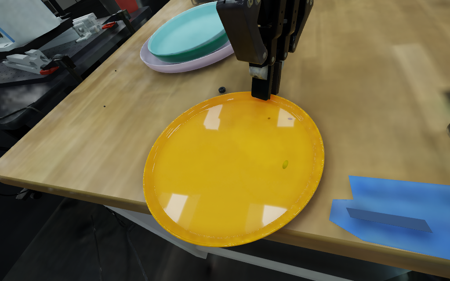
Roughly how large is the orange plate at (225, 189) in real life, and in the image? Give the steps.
Real span ≈ 17.3 cm
Edges: (149, 211), (317, 127)
Span in the image = √((317 − 149)² + (211 − 127)²) = 188 px
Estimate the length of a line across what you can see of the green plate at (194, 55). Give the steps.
Real span ≈ 13.1 cm
Edges: (158, 58), (227, 41)
Span in the image = √((227 − 158)² + (58 − 41)²) = 71 px
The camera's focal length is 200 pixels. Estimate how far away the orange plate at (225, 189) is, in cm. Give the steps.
Distance from the camera = focal length × real span / span in the image = 200 × 17.3 / 188 = 18.4 cm
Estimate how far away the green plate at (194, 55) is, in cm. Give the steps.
Distance from the camera = focal length × real span / span in the image = 200 × 13.1 / 71 = 36.9 cm
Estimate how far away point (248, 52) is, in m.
0.18
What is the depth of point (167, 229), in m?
0.16
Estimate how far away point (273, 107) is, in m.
0.23
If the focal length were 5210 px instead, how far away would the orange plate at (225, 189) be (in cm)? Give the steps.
Distance from the camera = focal length × real span / span in the image = 5210 × 17.3 / 188 = 479.4 cm
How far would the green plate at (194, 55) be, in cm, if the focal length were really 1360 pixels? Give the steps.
Distance from the camera = focal length × real span / span in the image = 1360 × 13.1 / 71 = 250.9 cm
